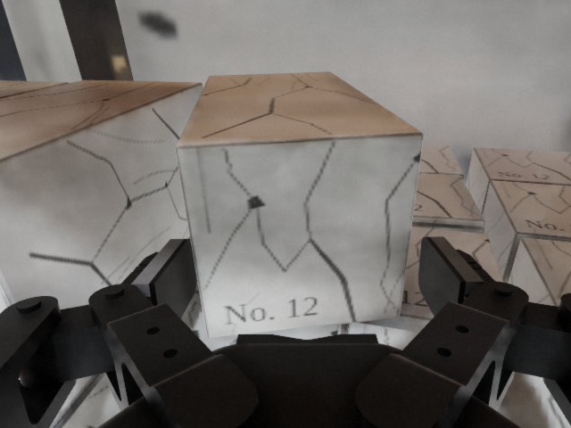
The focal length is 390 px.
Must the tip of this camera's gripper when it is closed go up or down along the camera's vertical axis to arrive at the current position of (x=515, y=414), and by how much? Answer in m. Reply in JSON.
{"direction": "down", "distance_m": 0.045}

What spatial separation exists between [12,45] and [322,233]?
1.702 feet

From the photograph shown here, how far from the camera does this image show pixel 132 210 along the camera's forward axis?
166 millimetres

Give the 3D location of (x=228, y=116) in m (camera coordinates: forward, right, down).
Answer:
(0.145, -0.021, -0.036)

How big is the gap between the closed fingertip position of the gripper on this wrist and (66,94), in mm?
143

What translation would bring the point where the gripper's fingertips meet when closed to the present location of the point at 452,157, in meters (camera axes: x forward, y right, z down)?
(0.166, 0.130, -0.063)

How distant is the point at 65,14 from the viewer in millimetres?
429

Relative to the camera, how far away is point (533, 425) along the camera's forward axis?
0.112 meters

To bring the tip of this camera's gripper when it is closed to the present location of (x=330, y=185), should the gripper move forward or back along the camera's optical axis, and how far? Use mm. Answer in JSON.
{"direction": "back", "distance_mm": 27}

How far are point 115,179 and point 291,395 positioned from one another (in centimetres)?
11.7

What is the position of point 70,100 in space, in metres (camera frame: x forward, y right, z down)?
(0.180, -0.096, -0.051)

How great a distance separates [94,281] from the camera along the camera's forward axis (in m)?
0.147

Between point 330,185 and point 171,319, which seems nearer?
point 171,319

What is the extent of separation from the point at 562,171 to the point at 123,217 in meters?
0.301

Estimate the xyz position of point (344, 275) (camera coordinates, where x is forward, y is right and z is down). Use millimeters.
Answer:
(142, 22, 22)

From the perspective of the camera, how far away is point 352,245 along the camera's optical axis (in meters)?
0.137

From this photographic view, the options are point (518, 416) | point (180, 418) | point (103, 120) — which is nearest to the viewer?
point (180, 418)

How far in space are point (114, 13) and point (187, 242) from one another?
1.374 feet

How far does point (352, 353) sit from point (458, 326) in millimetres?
22

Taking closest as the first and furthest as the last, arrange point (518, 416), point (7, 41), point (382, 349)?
point (382, 349)
point (518, 416)
point (7, 41)

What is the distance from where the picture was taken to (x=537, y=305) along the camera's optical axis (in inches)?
3.96

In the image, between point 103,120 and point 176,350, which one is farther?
point 103,120

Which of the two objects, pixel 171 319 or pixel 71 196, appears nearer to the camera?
pixel 171 319

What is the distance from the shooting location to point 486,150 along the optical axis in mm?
331

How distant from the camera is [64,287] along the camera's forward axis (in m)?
0.134

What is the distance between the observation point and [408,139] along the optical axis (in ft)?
0.396

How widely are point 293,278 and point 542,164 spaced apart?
0.261 metres
